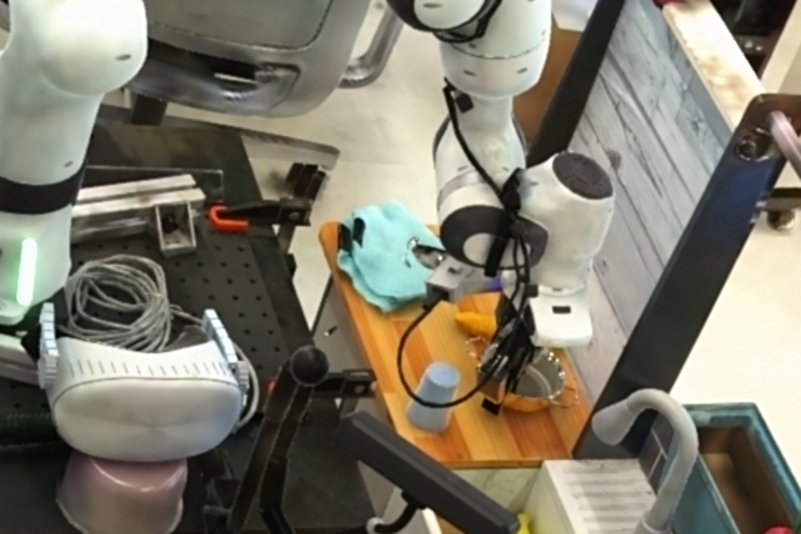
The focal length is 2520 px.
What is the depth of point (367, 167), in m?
4.103
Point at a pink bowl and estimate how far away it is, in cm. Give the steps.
Pixel: (105, 509)
Opposite edges: (54, 492), (182, 504)
Apparent span = √((182 − 54)² + (504 − 492)²) = 129 px
Real span ≈ 11.7 cm
Depth = focal length × real span / apparent span = 2520 × 11.7 / 129 = 228.6 cm
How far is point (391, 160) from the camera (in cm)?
413.9
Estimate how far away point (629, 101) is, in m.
2.833
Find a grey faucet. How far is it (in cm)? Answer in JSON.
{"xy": [619, 417], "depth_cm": 262.7}
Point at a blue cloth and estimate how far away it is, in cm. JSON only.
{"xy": [379, 232], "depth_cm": 298.9}
